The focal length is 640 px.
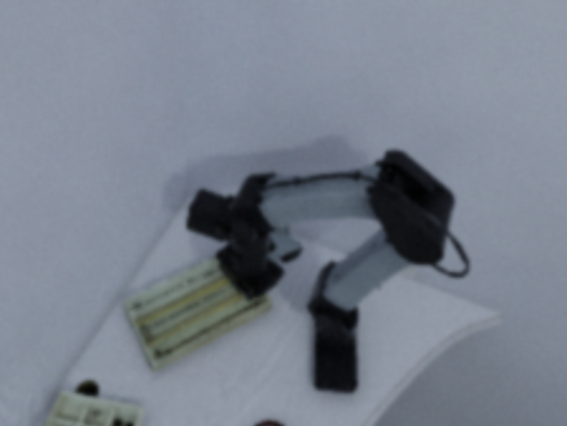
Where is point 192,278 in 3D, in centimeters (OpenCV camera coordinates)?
(-16.6, 11.9, 120.0)

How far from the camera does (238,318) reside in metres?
1.134

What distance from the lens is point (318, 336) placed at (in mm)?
1119

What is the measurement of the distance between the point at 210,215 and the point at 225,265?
0.121 m

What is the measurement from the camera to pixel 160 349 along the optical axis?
1.116 m

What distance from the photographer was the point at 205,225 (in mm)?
994

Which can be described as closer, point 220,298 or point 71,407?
point 71,407

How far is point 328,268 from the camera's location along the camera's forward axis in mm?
1035

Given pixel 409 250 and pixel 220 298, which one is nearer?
pixel 409 250

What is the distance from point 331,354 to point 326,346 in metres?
0.014

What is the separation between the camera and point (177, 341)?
112.6cm

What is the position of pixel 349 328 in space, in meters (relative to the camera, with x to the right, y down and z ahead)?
(0.106, 0.185, 1.075)

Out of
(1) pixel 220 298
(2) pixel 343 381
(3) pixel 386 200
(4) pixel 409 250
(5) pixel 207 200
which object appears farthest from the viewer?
(1) pixel 220 298

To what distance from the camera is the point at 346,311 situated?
1.014m

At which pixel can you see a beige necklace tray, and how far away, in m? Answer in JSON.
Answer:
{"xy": [152, 313], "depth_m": 1.153}

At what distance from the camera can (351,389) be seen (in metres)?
1.078

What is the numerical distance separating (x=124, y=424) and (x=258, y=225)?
384 mm

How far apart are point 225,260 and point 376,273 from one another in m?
0.269
